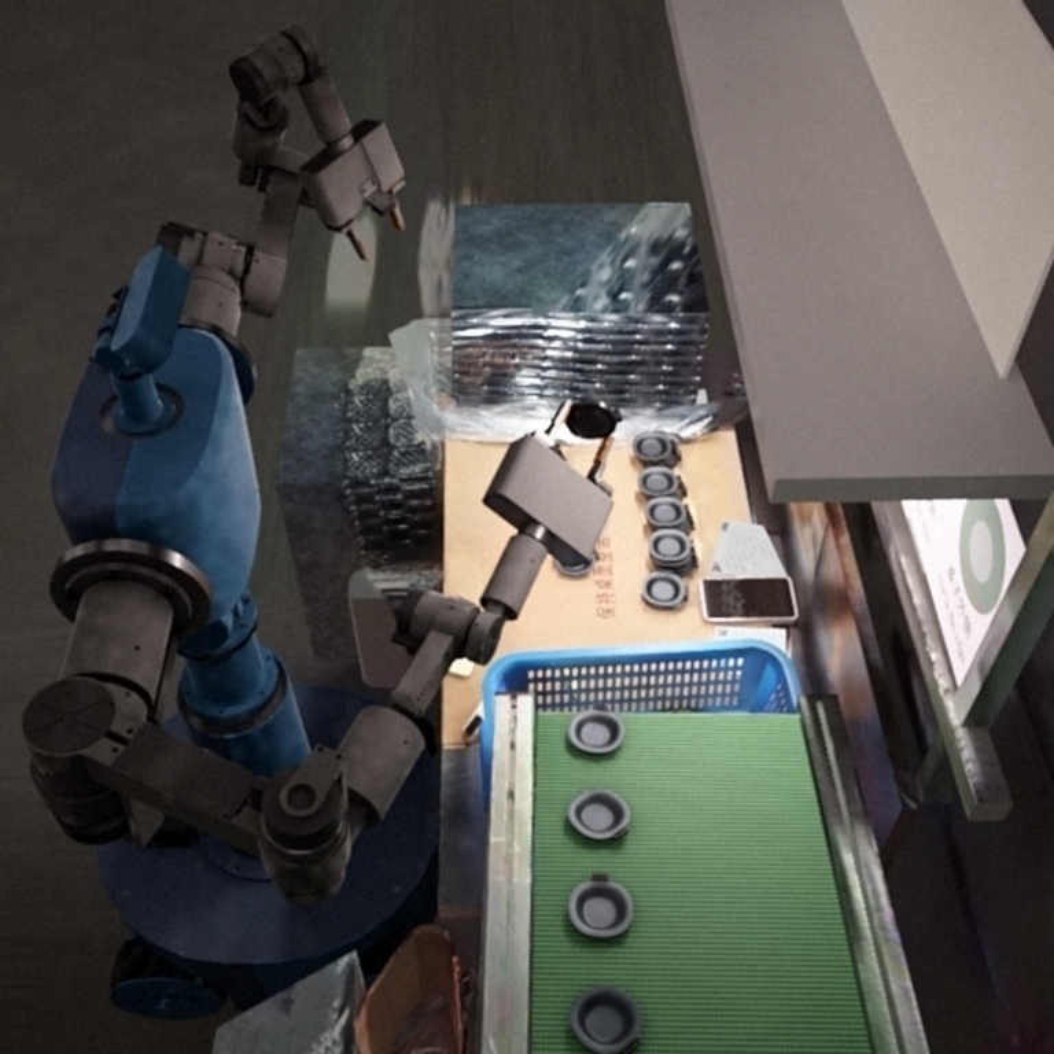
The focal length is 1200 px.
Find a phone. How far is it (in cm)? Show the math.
Location: (774, 603)
Endpoints: (701, 600), (794, 600)
Apparent size = 794 − 701 = 93 px
Real size ≈ 13.4 cm
Depth = focal length × real size / apparent size = 1200 × 13.4 / 93 = 172.9 cm
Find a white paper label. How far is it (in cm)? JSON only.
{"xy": [758, 553], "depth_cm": 179.5}
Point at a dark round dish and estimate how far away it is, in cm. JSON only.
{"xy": [578, 424], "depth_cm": 139.9}
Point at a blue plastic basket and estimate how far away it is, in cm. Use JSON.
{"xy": [758, 653], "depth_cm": 154.9}
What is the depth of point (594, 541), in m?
1.35
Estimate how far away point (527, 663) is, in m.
1.53
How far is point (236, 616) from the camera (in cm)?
159.8
